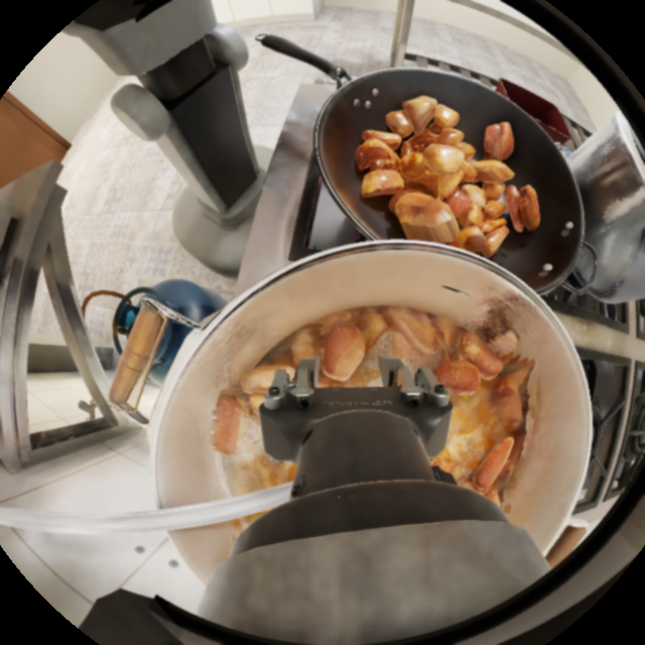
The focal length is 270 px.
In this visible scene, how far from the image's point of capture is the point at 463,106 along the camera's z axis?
26.8 cm

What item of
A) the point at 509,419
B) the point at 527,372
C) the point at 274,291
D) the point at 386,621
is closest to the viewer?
the point at 386,621

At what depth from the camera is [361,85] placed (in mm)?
244

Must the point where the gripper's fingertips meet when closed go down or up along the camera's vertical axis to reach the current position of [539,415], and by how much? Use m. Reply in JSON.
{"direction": "down", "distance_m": 0.063}

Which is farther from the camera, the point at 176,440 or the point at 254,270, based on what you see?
the point at 254,270

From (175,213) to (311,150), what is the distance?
84.0cm

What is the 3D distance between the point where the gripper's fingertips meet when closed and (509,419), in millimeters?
199

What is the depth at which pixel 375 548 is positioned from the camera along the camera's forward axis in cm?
2.6

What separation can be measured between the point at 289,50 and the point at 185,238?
821 millimetres

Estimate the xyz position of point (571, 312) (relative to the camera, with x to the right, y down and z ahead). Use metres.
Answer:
(0.390, -0.015, 0.294)

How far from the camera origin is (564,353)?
0.157 m

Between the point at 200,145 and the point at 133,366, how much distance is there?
1.800 feet

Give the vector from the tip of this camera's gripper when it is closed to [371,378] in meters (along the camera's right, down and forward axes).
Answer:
(0.024, 0.021, 0.016)

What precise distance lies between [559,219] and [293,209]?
0.354 meters

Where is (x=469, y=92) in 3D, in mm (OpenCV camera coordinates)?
(210, -329, 245)

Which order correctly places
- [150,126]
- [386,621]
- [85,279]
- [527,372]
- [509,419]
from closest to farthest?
1. [386,621]
2. [527,372]
3. [509,419]
4. [150,126]
5. [85,279]

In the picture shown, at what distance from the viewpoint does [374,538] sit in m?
0.027

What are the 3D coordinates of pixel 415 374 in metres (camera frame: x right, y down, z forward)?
(0.058, 0.032, 0.160)

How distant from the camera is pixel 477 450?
0.241 m

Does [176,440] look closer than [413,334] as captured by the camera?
Yes

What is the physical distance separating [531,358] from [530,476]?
13.7 cm

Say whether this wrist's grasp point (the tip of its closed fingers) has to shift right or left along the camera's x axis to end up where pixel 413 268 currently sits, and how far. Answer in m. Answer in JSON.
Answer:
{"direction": "right", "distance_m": 0.044}

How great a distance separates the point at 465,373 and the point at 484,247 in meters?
0.144

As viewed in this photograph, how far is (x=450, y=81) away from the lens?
9.48 inches

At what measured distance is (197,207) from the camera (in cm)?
90.3

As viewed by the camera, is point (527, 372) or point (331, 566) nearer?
point (331, 566)

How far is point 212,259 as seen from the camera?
35.18 inches
